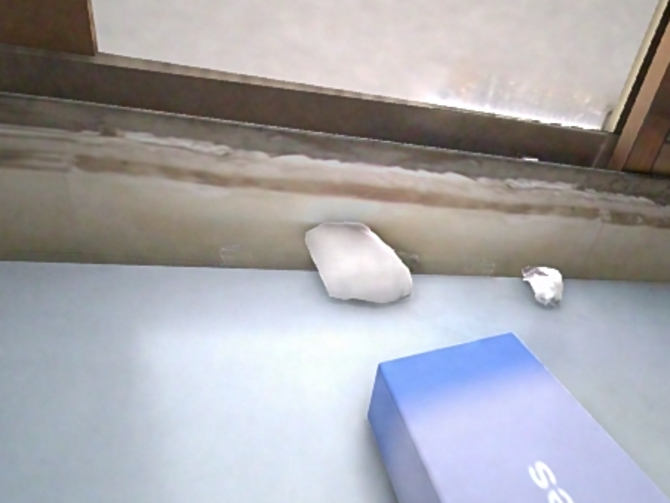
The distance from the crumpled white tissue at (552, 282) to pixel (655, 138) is 0.249 m.
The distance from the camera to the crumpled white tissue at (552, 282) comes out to 0.356 m.
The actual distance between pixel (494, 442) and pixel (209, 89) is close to 0.384 m.
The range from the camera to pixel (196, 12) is 0.333 m.
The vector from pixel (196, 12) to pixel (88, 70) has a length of 0.119 m.
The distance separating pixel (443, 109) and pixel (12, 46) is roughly 0.435 m.
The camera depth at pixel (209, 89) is 0.364 m.
